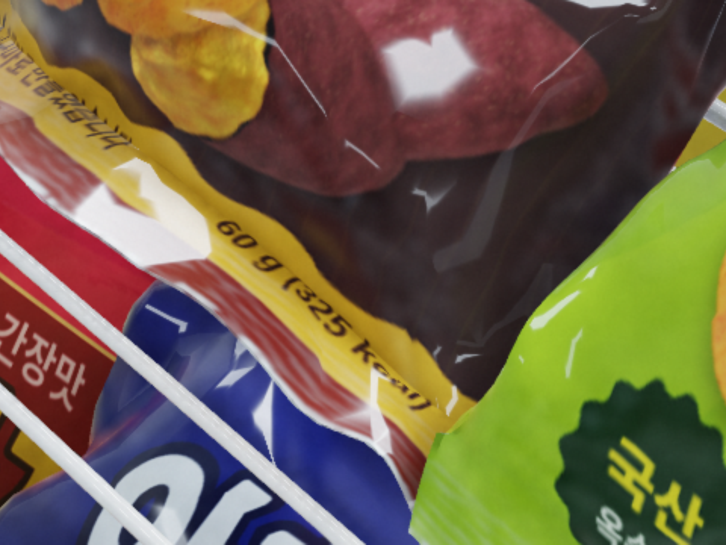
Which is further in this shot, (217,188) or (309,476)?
(309,476)

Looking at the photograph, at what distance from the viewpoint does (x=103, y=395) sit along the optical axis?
1.936ft

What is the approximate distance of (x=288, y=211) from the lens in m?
0.43

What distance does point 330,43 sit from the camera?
423 millimetres

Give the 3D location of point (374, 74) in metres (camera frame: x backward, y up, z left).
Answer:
(-0.420, 0.026, -0.002)

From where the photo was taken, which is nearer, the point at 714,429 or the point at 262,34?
the point at 714,429

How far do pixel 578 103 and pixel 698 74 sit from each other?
18 mm

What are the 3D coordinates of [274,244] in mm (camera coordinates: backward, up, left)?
(-431, 4, 12)

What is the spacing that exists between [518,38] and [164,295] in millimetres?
187

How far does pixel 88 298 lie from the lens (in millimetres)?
636

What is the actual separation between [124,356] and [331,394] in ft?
0.17

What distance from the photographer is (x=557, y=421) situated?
0.39 m

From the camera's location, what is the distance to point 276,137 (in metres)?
0.43

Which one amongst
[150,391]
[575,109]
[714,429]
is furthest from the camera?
[150,391]

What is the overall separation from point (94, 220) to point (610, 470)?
0.09m

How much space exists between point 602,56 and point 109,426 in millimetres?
195

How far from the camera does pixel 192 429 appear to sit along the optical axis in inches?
21.64

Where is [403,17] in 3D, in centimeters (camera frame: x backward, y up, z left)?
(-42.1, 3.4, -0.5)

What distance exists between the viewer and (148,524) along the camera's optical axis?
419 millimetres

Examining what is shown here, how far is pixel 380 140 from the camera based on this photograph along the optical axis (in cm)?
41.9

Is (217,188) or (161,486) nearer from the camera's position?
(217,188)

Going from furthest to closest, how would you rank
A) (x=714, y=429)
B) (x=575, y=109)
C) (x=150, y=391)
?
(x=150, y=391) > (x=575, y=109) > (x=714, y=429)

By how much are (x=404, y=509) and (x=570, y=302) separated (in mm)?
141
